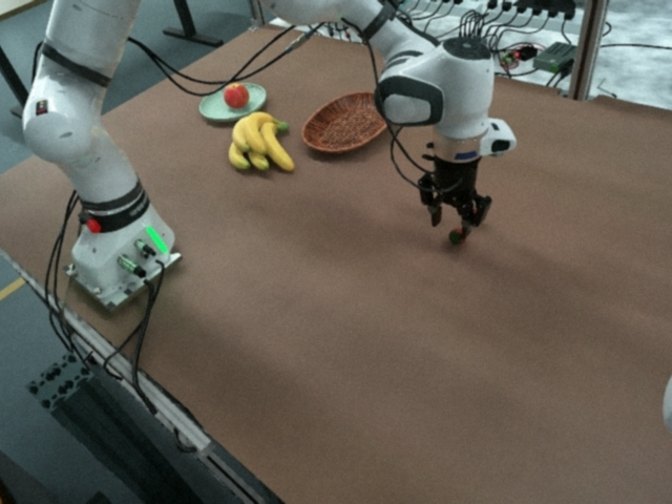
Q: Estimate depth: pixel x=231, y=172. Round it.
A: 1.3 m.
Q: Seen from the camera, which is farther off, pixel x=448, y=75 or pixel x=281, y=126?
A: Pixel x=281, y=126.
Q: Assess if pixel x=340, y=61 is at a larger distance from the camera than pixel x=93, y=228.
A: Yes.
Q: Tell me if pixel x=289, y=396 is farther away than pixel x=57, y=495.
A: No.
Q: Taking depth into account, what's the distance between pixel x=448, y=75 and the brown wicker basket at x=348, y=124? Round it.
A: 0.6 m.
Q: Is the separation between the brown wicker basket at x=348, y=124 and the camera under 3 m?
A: Yes.
